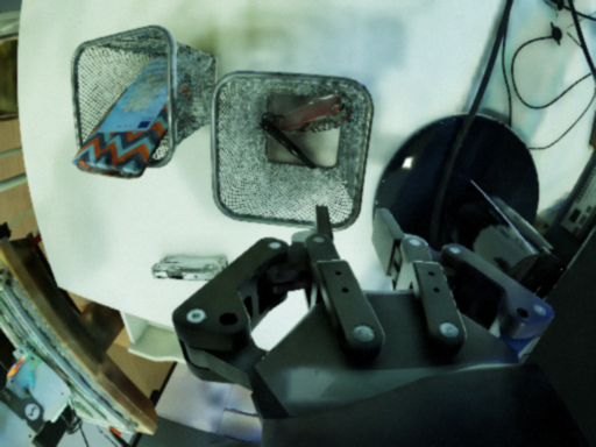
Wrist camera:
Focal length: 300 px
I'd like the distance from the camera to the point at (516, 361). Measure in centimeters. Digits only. 6.6
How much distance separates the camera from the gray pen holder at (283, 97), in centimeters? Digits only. 26.0
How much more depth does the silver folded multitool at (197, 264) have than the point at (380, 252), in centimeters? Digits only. 17.2
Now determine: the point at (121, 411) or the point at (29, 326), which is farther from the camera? point at (121, 411)
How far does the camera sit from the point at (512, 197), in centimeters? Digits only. 25.3
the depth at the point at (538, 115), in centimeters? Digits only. 22.9
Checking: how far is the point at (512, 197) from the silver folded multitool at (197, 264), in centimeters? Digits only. 35.4
